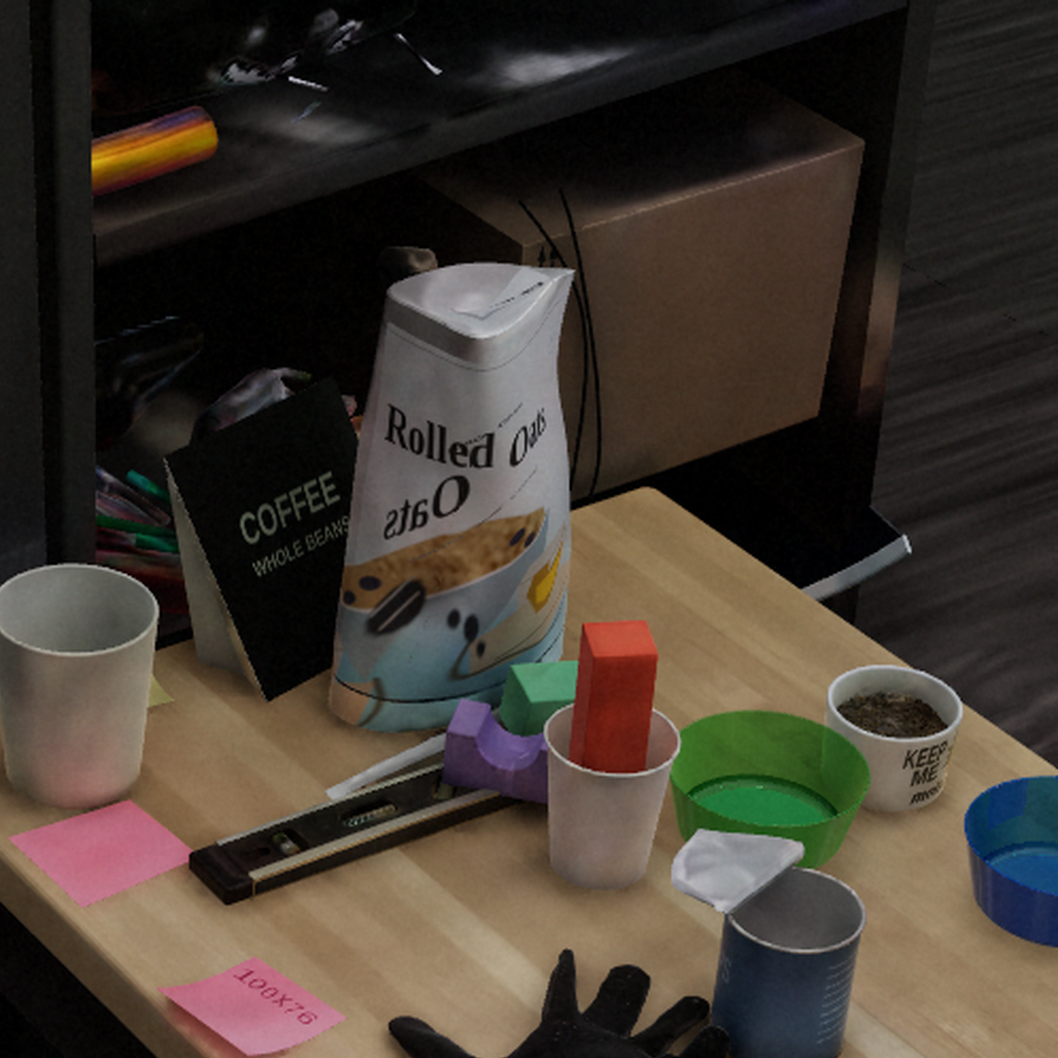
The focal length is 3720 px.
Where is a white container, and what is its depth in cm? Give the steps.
Location: (64, 651)
Endpoints: (74, 565), (74, 809)
Size in the image = 809 − 565 = 244 px
Physical size ≈ 14.5 cm
Distance from the camera = focal length × physical size / size in the image = 3720 × 14.5 / 244 = 221.1 cm
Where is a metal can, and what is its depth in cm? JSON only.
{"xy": [787, 1022], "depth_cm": 199.9}
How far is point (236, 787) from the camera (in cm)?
222.6
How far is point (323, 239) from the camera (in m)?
3.00
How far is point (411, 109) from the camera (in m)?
2.65
